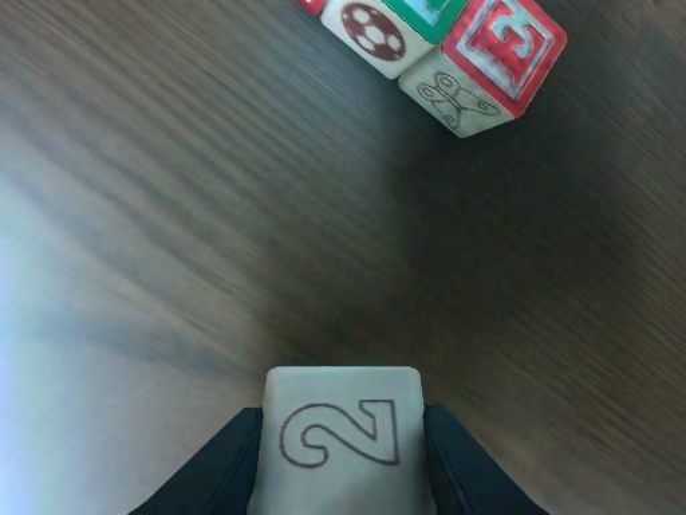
Distance from the fingertips to the letter block seen at (474, 65): 9.9 cm.
